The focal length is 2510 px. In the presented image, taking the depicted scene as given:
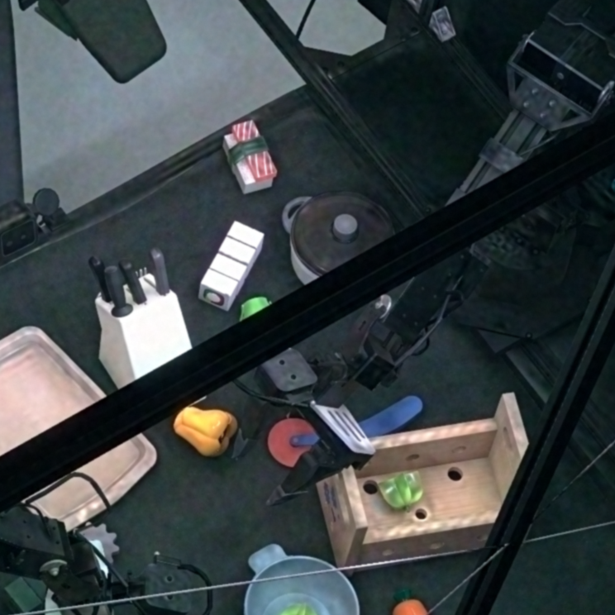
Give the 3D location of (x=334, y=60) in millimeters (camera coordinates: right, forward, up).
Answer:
(32, 2977, 293)

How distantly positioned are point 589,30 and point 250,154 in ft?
1.759

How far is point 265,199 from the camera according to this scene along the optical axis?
9.428 ft

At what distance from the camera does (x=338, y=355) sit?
2.485 m

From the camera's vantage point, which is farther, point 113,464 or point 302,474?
point 113,464

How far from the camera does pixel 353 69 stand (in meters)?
2.978

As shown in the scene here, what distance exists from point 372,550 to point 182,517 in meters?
0.211

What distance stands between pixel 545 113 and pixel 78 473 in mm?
572

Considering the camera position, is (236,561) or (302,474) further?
(236,561)

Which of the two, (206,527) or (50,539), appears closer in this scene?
(50,539)

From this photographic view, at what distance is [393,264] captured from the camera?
4.402 ft

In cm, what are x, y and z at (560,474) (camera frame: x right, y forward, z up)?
(27.7, 274.4, -18.3)

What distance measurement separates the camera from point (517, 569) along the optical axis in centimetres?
268.4

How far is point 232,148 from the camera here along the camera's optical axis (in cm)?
286.9

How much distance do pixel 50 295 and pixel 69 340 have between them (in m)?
0.060

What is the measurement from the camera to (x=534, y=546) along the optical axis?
106.25 inches

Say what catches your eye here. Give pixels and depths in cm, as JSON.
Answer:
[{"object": "white sushi slice", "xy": [222, 267], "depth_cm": 278.1}, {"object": "toy knife", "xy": [163, 286], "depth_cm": 263.8}]

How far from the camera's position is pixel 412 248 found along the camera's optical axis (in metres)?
1.354
